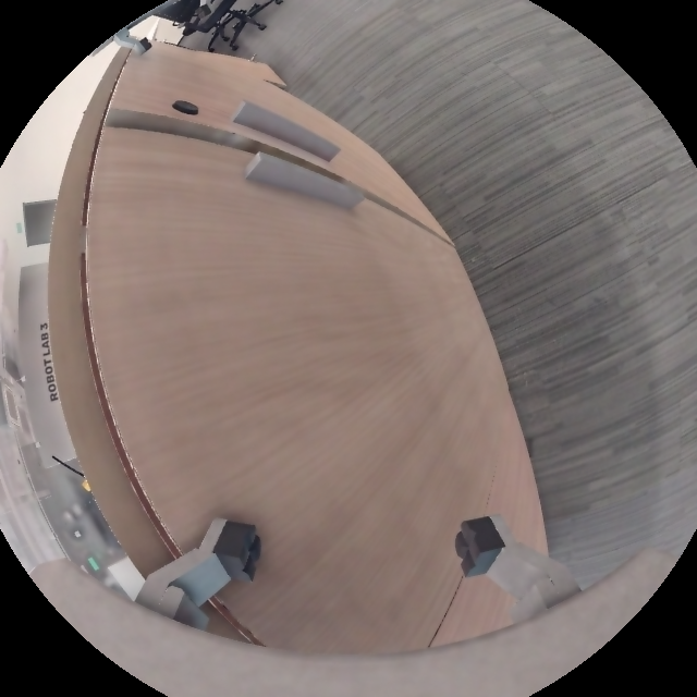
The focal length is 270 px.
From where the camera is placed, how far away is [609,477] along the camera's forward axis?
1.822 ft

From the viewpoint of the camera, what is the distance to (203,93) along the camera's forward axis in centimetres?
14.4

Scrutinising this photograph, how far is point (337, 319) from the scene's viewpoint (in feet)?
0.585

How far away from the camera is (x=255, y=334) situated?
126 millimetres

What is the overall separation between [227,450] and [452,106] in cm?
110.3

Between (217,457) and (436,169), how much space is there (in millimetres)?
965

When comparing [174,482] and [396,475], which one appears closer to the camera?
[174,482]

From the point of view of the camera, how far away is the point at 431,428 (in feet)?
0.767

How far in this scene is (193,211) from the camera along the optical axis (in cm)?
11.4

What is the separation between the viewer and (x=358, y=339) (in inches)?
7.48

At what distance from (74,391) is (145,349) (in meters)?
0.038

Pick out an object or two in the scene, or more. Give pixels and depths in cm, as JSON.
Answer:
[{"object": "cabinet door", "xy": [200, 104], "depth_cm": 13.1}]

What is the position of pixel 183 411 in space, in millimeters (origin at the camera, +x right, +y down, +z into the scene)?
(-63, 24, 88)

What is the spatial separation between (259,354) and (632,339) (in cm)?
96.0

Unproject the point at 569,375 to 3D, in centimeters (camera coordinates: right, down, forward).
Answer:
(67.6, 8.2, 63.3)

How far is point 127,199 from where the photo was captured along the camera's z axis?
0.085 metres

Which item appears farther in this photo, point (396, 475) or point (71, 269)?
point (396, 475)
